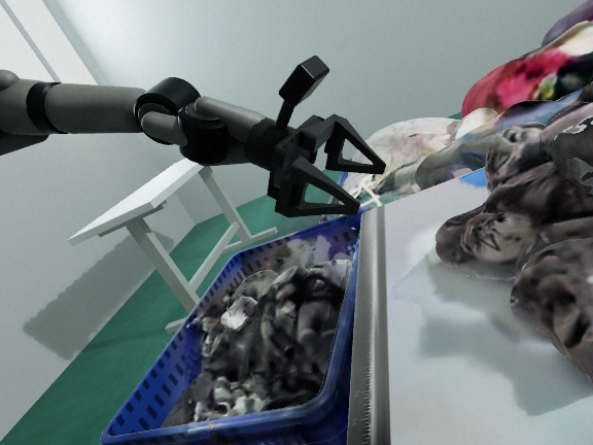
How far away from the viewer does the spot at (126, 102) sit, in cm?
49.3 cm
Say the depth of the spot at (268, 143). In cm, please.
45.9 cm
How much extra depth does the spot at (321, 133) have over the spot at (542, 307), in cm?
17.9 cm
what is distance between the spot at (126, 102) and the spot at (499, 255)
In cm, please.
43.1 cm
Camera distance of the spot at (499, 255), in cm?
34.2 cm
